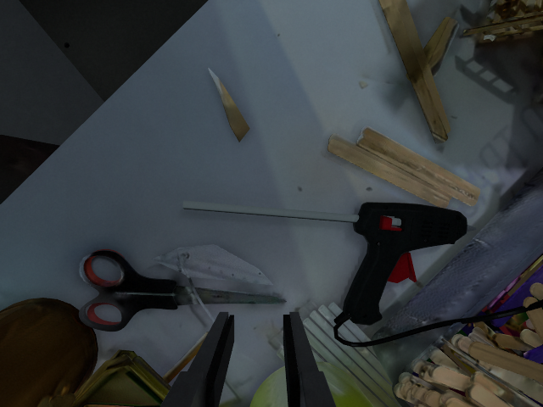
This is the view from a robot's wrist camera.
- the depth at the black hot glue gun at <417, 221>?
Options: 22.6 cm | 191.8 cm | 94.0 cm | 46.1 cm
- 22.6 cm
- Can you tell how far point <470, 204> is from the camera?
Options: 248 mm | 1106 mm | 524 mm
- 248 mm
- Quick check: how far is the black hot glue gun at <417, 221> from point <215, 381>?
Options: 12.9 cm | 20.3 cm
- 20.3 cm
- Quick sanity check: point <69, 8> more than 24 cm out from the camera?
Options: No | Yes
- Yes
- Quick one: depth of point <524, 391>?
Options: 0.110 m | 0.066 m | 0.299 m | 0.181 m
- 0.181 m
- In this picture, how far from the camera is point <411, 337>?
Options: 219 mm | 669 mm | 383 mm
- 219 mm
